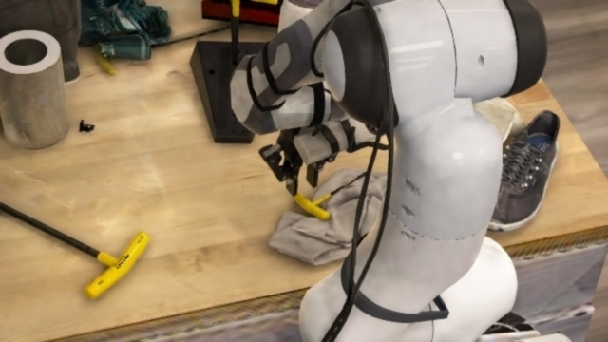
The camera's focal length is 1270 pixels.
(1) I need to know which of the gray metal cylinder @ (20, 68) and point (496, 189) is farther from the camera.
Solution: The gray metal cylinder @ (20, 68).
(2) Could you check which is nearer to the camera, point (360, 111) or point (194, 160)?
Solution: Point (360, 111).
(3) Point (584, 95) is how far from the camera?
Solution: 339 cm.
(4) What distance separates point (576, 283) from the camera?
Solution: 197 cm.
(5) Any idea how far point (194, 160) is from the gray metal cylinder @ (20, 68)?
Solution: 29 cm.
